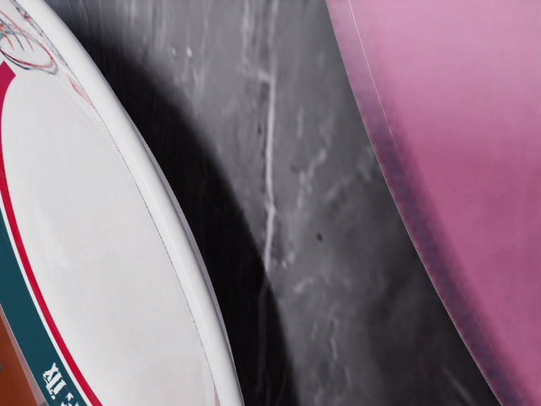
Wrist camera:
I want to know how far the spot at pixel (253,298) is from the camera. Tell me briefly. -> Depth: 103 millimeters.
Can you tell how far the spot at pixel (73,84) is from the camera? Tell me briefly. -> That's 107 millimeters.
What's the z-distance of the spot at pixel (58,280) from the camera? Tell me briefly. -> Depth: 193 millimeters.
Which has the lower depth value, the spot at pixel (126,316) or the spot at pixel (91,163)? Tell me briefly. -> I'd say the spot at pixel (91,163).
